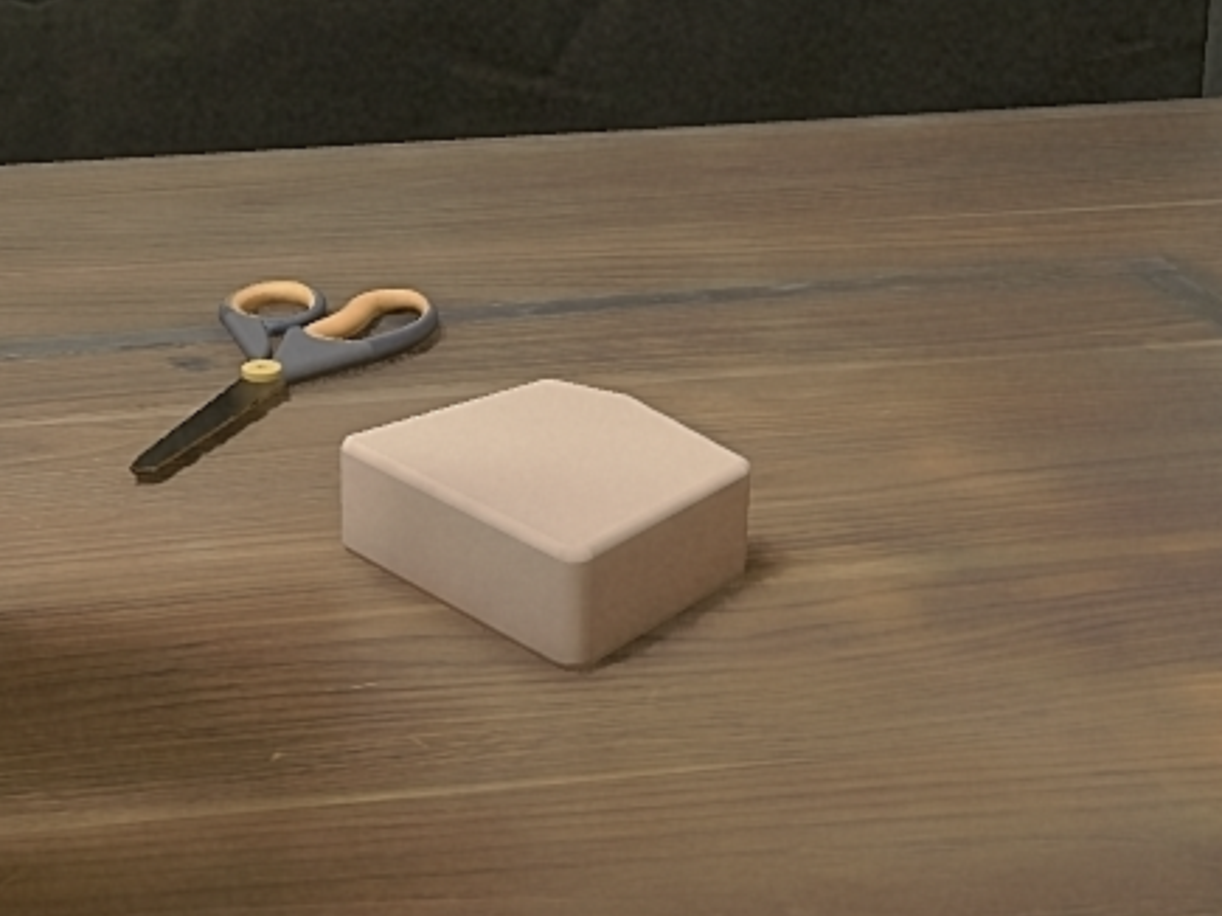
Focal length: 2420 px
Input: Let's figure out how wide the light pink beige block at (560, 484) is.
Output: About 11.6 cm.
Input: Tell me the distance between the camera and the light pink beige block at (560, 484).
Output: About 74.1 cm.
